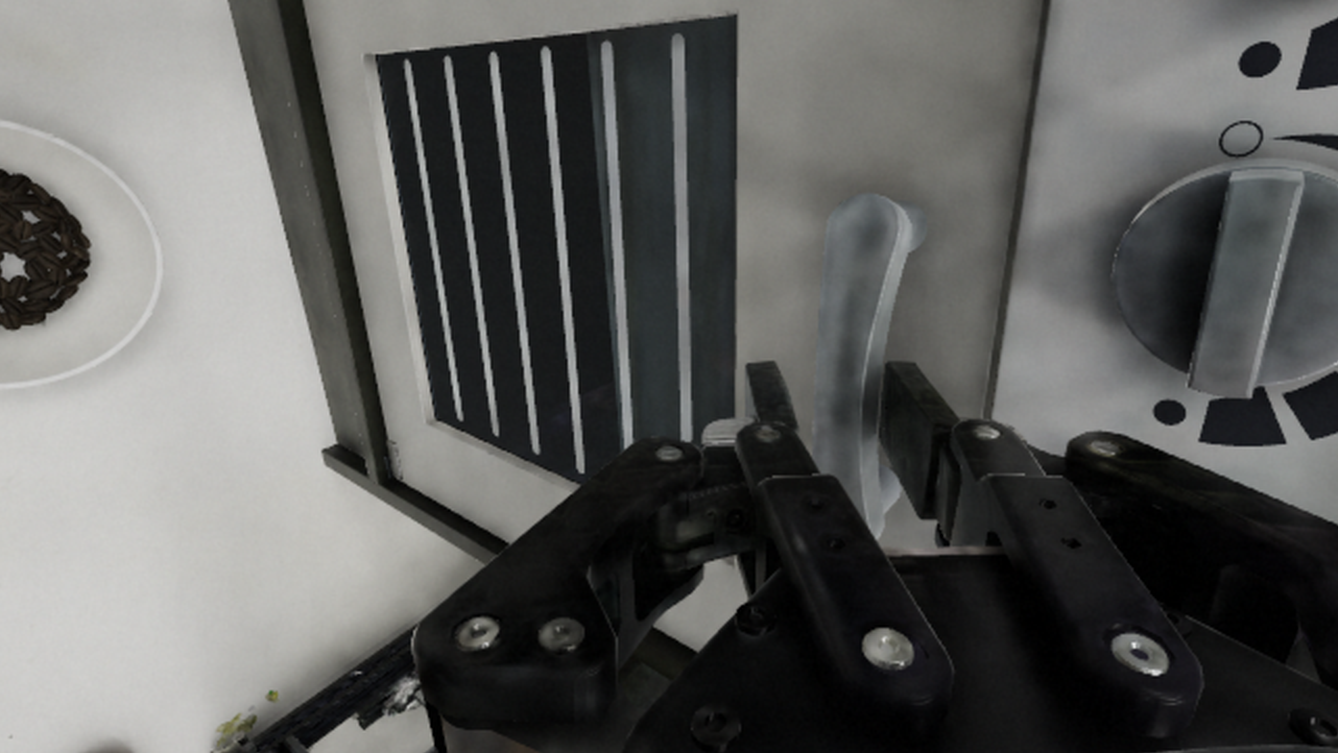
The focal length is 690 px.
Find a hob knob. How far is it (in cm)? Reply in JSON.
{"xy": [1318, 276], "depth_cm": 12.0}
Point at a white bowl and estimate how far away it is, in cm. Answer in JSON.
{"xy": [82, 330], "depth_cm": 34.2}
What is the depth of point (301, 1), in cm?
33.7
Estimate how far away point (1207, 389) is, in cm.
12.7
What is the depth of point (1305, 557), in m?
0.091
